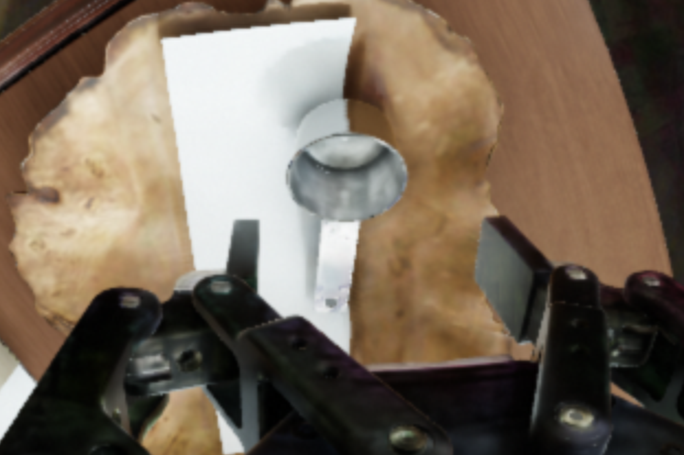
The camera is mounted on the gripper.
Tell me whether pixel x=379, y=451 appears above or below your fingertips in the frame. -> below
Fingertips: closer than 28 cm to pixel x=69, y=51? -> yes
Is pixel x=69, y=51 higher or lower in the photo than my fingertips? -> higher
